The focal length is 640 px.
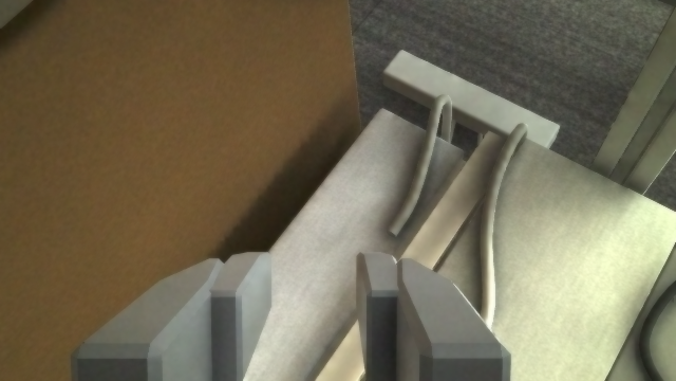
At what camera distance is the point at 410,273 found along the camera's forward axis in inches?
4.96

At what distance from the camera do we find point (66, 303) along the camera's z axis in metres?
0.352

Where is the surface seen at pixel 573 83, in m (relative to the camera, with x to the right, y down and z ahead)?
(0.401, -0.183, 1.086)

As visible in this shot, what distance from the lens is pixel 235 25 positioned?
14.06 inches

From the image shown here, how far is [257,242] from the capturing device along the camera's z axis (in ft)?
1.739

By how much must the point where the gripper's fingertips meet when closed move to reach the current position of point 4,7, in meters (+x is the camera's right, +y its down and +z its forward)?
(-0.110, -0.086, 0.056)

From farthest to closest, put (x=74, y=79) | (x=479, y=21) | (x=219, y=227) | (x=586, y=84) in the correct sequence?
(x=479, y=21), (x=586, y=84), (x=219, y=227), (x=74, y=79)

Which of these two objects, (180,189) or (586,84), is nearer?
(180,189)

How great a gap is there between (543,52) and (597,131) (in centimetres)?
18.0

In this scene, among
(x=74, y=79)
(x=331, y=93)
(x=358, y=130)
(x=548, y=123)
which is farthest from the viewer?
(x=548, y=123)

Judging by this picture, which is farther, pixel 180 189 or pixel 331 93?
pixel 331 93

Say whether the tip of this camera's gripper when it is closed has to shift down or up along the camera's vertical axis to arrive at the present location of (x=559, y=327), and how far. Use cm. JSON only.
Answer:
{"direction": "down", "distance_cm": 6.2}

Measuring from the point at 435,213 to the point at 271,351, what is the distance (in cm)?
14.4

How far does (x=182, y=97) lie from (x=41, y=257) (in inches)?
4.31

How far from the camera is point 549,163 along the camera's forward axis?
448 millimetres

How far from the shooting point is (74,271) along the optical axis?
0.345 meters

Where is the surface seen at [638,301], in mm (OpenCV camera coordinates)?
(188, 69, 398)

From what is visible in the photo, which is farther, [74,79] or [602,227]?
[602,227]

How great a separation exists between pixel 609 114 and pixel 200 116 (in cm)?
86.5

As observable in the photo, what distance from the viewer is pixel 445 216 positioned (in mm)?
435

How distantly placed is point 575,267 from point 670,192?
67.2cm

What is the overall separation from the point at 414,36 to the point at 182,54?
0.886m

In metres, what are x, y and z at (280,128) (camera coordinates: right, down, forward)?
(-0.042, -0.045, 0.464)

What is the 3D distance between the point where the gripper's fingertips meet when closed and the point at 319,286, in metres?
0.271

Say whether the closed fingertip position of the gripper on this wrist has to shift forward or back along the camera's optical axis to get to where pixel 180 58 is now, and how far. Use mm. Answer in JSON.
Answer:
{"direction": "forward", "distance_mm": 166}

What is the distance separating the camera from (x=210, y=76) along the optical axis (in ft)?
1.186

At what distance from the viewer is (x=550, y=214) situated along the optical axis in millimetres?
430
